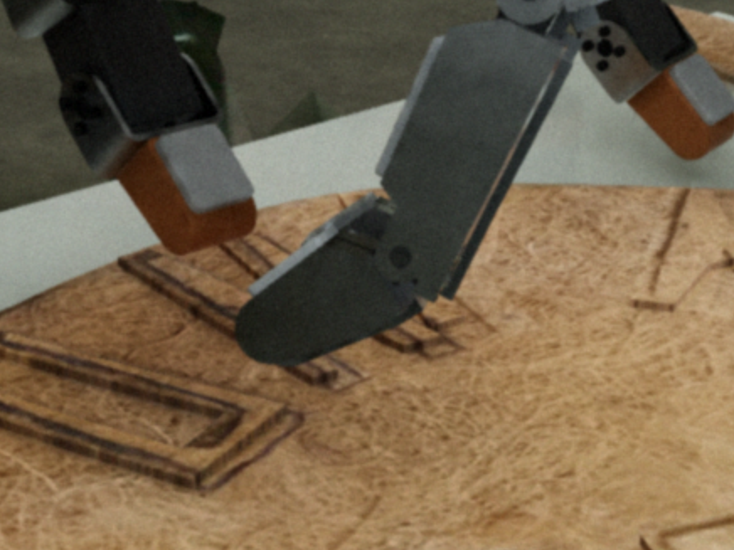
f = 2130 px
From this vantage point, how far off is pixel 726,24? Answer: 886 millimeters
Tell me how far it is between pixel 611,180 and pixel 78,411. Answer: 251 millimeters
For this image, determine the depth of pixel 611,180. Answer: 731 millimeters
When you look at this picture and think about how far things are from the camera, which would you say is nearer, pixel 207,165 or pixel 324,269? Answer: Pixel 324,269
